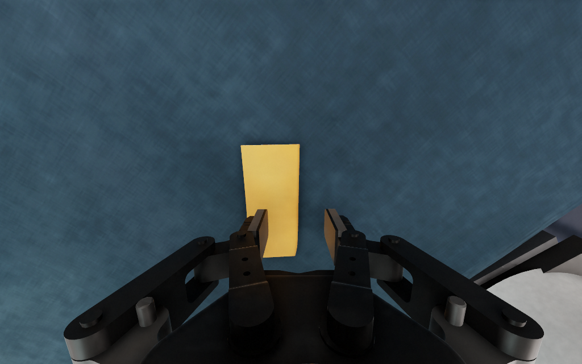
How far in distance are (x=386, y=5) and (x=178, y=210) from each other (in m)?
0.210

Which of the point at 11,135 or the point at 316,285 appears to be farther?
the point at 11,135

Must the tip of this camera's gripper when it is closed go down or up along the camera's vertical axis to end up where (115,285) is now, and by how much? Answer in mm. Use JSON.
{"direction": "down", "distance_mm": 67}

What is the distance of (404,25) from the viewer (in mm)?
144

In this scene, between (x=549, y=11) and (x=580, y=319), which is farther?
(x=580, y=319)

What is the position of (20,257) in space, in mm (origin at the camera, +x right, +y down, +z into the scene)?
(-234, 65, 189)

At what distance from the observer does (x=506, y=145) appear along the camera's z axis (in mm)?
177

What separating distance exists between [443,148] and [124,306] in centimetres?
21.5

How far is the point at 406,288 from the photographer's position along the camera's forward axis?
103mm

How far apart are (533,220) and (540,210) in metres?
0.011

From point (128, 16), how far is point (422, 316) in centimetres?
22.1

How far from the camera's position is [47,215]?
177mm

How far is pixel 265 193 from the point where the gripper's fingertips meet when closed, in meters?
0.039

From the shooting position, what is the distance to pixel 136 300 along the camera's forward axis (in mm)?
72

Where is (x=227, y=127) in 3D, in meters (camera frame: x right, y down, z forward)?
(-0.047, -0.040, 0.160)

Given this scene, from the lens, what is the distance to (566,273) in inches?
8.29

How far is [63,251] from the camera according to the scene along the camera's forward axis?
0.621 ft

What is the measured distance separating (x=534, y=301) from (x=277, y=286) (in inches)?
10.31

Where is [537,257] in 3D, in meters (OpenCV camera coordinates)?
(0.250, 0.076, 0.221)

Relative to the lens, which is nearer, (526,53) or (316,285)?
(316,285)

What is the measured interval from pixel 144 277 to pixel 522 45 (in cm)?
26.1

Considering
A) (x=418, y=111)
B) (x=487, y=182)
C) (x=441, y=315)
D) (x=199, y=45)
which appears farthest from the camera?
(x=487, y=182)

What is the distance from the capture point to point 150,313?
71 millimetres

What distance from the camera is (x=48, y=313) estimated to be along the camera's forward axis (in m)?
0.213

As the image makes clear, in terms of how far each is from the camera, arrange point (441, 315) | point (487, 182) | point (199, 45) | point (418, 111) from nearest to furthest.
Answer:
point (441, 315) → point (199, 45) → point (418, 111) → point (487, 182)

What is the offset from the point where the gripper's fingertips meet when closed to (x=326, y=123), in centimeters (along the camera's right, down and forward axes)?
(2.3, -7.4, 0.8)

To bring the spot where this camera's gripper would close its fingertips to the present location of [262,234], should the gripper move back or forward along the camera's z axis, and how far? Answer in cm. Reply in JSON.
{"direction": "back", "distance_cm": 2.2}
